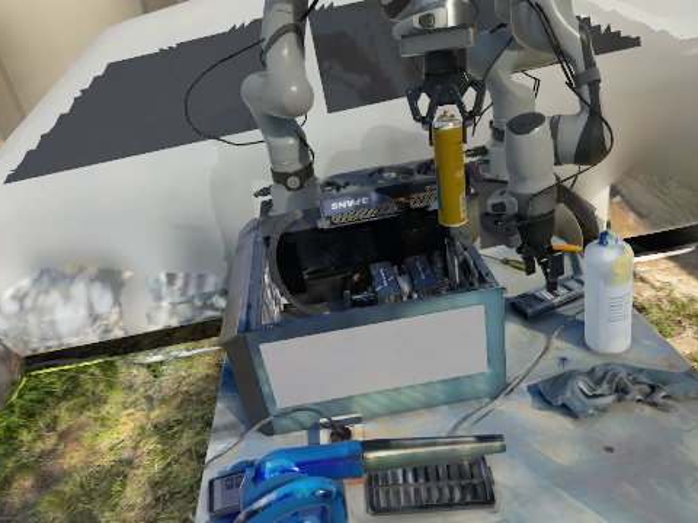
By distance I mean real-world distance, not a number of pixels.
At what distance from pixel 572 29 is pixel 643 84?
3.426 ft

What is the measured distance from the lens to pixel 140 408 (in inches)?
90.10

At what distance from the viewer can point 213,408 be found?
7.244 feet

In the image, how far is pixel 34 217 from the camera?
6.484 feet

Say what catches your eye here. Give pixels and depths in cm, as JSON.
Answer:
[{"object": "graphics card", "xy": [418, 182], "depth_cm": 119.8}, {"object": "dark slatted panel", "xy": [436, 506], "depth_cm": 84.0}, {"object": "blue air blower", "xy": [274, 477], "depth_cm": 76.2}, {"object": "grey rag", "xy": [592, 382], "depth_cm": 97.8}, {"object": "grey bit tray", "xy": [532, 297], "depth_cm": 123.7}]

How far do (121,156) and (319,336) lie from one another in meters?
1.331

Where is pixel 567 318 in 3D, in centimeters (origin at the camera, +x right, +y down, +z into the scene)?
(43.5, 11.5, 113.9)

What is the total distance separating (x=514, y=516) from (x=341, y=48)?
1530 millimetres

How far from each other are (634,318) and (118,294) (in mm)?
1771

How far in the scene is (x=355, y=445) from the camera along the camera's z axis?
2.578 feet

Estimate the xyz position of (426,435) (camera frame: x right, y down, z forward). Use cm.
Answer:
(13.5, 30.3, 98.7)

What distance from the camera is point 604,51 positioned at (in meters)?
1.882

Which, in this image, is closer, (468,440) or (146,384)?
(468,440)

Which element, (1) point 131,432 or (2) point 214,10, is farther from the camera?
(1) point 131,432

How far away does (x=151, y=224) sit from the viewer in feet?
6.629

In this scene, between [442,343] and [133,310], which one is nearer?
[442,343]

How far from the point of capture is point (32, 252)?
204.0 centimetres

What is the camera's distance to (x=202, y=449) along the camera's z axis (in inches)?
79.81
